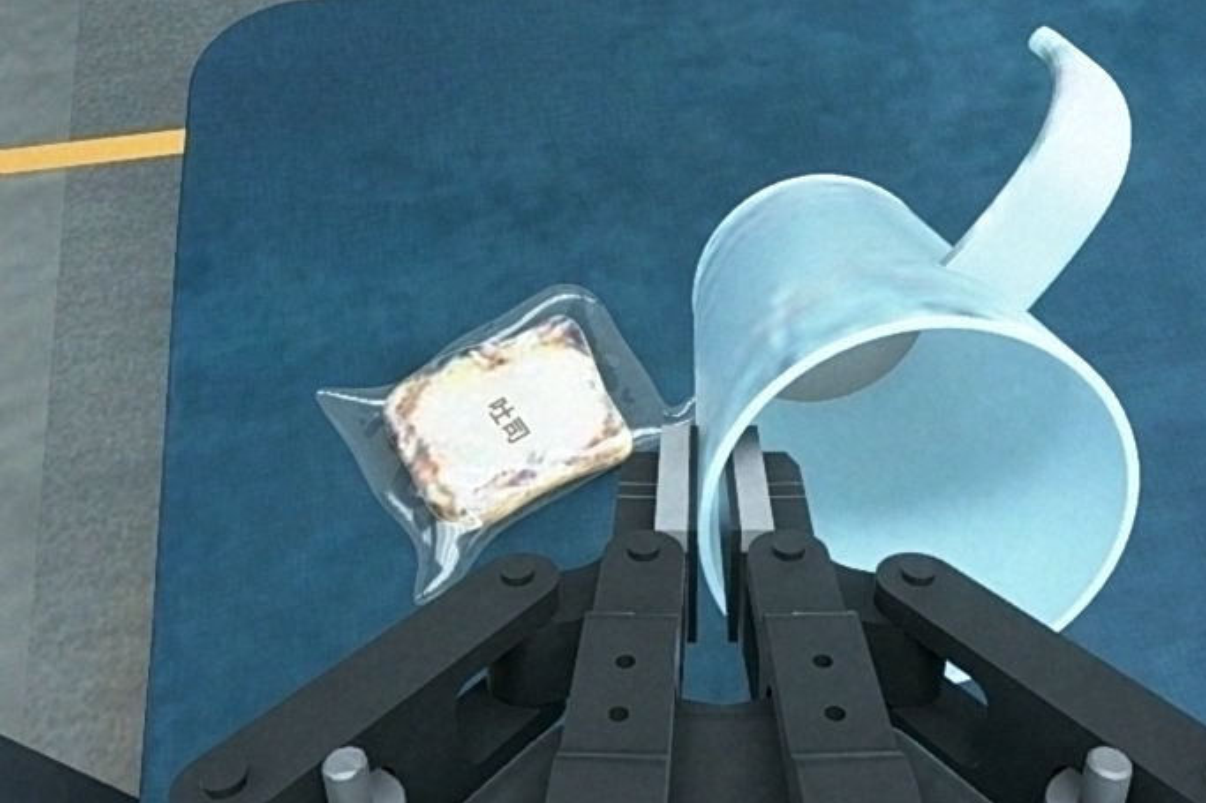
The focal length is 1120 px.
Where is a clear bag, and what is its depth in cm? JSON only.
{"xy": [567, 392], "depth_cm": 47.7}
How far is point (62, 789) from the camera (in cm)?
52.0
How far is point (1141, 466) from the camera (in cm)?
48.3
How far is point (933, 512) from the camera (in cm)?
24.5
